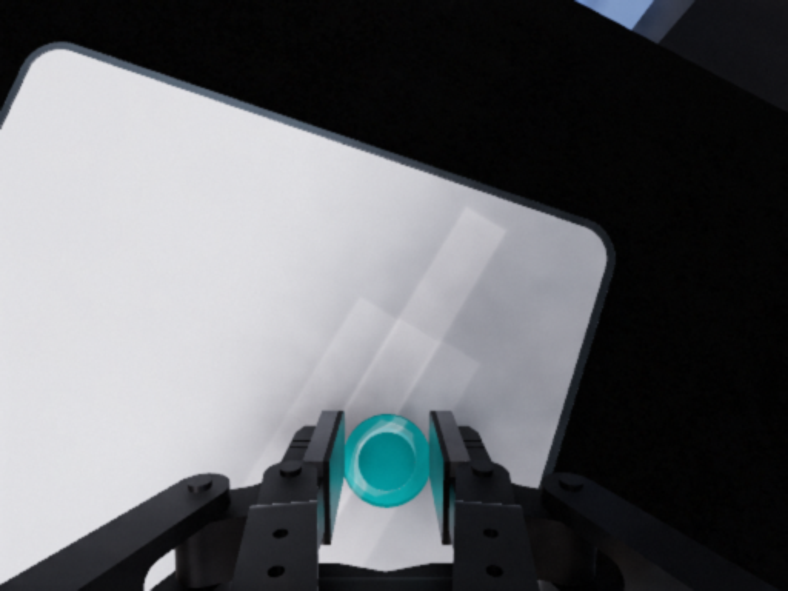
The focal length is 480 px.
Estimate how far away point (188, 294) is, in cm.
17.1
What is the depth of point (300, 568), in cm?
7.1
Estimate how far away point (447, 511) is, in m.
0.118
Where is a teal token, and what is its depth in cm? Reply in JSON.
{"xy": [396, 457], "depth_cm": 15.2}
